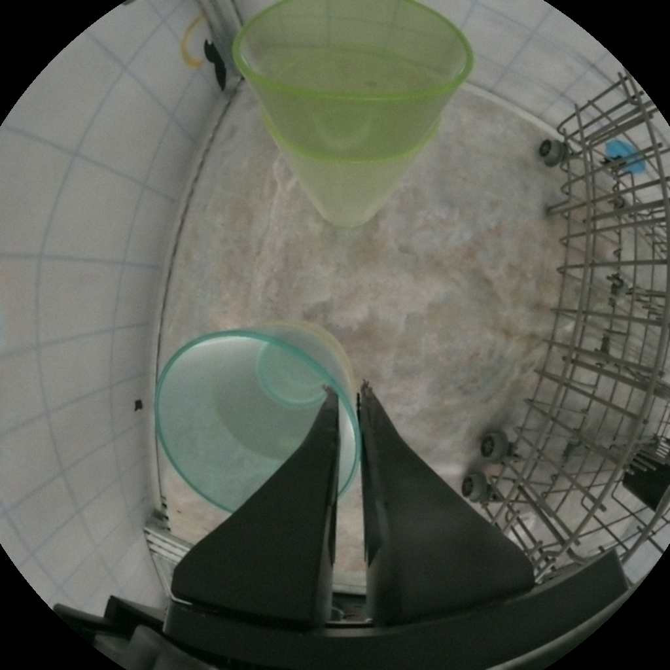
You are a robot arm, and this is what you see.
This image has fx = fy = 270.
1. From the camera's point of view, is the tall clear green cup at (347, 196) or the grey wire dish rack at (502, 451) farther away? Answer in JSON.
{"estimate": "grey wire dish rack"}
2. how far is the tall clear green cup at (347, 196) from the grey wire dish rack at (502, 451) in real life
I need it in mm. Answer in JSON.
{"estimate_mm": 260}
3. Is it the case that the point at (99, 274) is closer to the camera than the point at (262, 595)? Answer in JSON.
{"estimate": false}
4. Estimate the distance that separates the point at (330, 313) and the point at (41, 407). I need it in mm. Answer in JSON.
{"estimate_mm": 284}
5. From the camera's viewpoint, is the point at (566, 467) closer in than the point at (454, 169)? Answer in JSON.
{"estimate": false}
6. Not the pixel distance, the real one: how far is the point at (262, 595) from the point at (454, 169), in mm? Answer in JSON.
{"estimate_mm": 303}
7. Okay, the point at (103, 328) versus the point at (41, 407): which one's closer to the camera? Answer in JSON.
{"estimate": "point at (41, 407)"}
